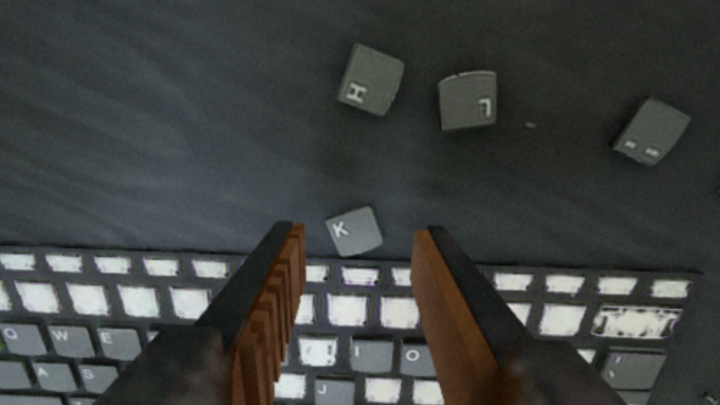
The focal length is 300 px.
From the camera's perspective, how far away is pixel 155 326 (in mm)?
109

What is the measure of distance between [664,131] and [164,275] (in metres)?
0.161

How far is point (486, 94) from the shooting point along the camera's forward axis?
8.3 cm

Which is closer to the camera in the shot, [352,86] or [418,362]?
[352,86]

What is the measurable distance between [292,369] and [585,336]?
0.110m

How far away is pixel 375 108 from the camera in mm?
83

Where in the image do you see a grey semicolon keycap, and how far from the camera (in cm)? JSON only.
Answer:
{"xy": [643, 131], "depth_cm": 8.7}

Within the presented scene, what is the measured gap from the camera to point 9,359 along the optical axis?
113 mm

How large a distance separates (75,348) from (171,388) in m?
0.132

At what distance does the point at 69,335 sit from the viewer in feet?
0.354

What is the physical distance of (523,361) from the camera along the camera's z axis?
3.1 centimetres

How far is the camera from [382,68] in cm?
8.0

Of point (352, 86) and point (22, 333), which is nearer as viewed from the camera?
point (352, 86)

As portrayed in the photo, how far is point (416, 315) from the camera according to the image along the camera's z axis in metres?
0.108

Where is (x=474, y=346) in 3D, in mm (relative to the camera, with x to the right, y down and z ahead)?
(14, 18, 39)

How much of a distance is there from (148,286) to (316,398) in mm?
77

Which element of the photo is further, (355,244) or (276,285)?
(355,244)

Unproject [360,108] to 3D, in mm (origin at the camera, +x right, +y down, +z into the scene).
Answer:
(0, -27, 83)
